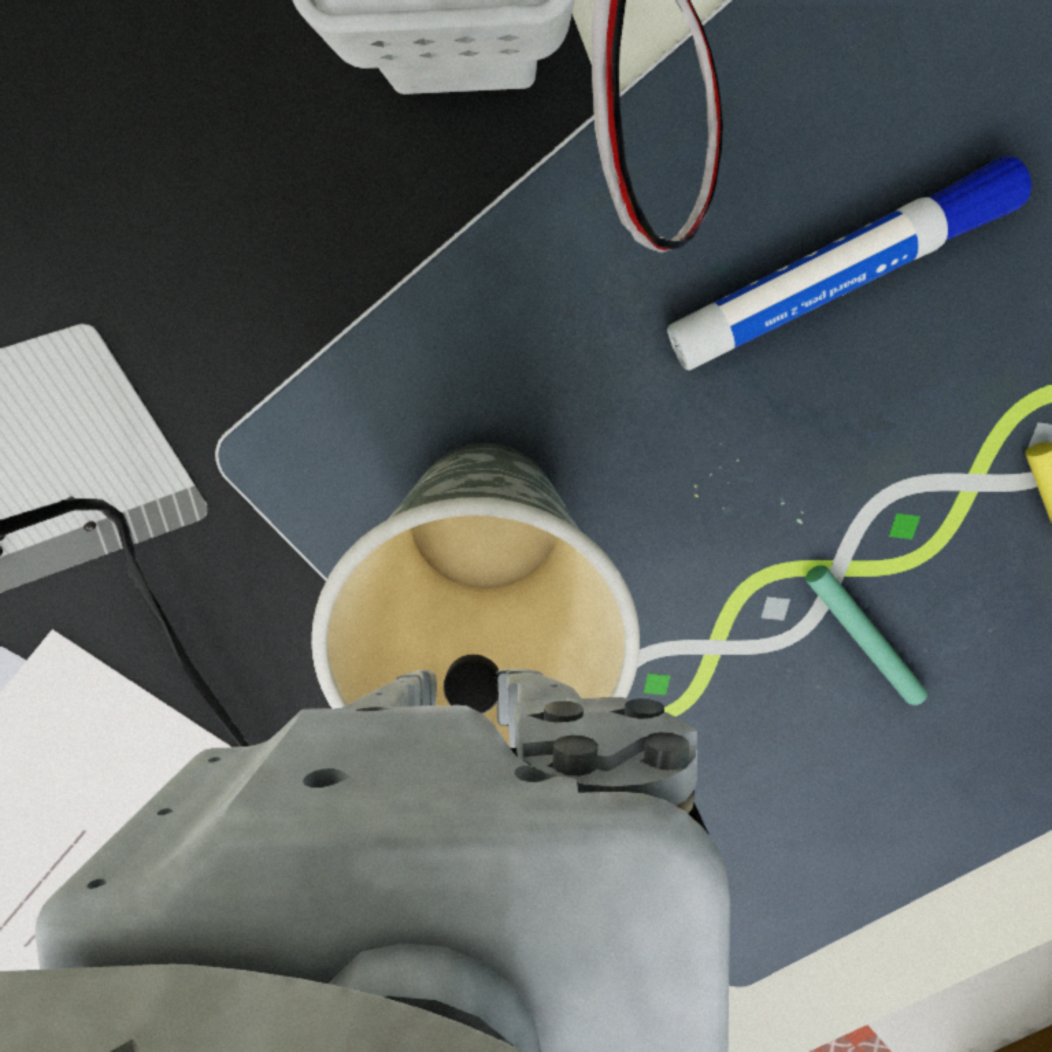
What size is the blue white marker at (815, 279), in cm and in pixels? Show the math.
Actual size ≈ 9.3 cm
Edges: (674, 350), (944, 215)
Apparent size = √((944 - 674)² + (350 - 215)²) = 302 px
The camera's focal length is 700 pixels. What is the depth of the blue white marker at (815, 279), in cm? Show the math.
Depth = focal length · actual size / apparent size = 700 · 9.3 / 302 = 21.6 cm
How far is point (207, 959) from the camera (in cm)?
6.3
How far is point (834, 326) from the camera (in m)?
0.248
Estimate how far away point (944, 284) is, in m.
0.243
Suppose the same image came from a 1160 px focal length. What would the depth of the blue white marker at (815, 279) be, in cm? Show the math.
Depth = focal length · actual size / apparent size = 1160 · 9.3 / 302 = 35.7 cm
